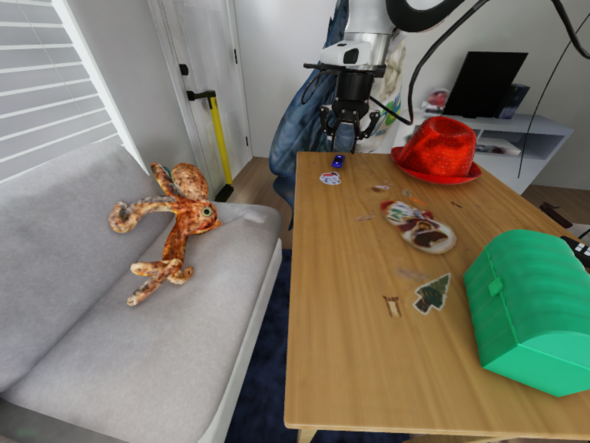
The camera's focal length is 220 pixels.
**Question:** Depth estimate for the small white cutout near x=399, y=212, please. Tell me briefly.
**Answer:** It's about 420 millimetres away.

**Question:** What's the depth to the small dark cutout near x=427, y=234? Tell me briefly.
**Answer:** It's about 375 millimetres away.

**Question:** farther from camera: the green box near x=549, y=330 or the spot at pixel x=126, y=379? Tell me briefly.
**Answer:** My answer is the spot at pixel x=126, y=379.

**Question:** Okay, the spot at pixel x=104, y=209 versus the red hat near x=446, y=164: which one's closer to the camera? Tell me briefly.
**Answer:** The closer one is the red hat near x=446, y=164.

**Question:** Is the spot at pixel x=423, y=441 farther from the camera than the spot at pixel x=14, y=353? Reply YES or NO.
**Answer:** YES

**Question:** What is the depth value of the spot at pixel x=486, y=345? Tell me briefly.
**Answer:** Somewhere near 229 millimetres.

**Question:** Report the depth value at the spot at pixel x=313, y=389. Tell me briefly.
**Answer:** The spot at pixel x=313, y=389 sits about 213 millimetres away.

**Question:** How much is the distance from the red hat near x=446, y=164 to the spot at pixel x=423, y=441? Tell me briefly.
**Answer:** About 877 millimetres, straight-line.

